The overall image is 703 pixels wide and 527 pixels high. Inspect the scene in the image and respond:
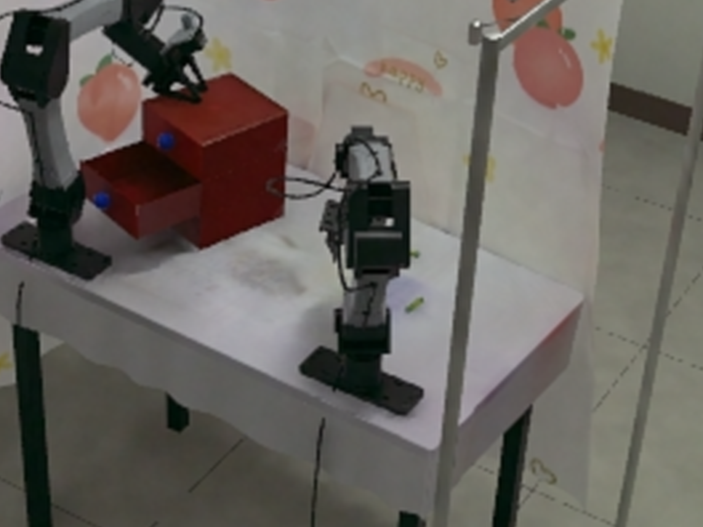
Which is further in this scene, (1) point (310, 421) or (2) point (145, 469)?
(2) point (145, 469)

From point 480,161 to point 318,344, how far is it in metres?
0.831

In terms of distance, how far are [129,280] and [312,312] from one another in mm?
324

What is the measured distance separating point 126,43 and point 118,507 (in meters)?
1.062

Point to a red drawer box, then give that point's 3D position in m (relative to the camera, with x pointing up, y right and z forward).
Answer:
(150, 179), at (0.150, -0.359, 3.013)

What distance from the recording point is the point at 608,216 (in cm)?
447.3

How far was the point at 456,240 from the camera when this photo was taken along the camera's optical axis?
3037 mm

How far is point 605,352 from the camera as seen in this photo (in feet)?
13.102

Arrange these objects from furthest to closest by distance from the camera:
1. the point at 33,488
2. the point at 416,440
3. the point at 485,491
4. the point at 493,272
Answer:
the point at 485,491, the point at 33,488, the point at 493,272, the point at 416,440

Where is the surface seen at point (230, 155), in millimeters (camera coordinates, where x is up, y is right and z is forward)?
(186, -209, 2908)

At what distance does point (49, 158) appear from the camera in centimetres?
279.1

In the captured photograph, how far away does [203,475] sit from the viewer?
3586mm

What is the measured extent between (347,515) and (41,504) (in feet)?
2.048

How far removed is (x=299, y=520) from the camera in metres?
3.489

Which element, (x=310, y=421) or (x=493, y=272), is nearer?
(x=310, y=421)

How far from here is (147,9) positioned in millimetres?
2939

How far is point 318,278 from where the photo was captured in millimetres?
2924

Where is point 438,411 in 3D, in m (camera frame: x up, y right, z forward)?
(-0.232, 0.136, 2.649)
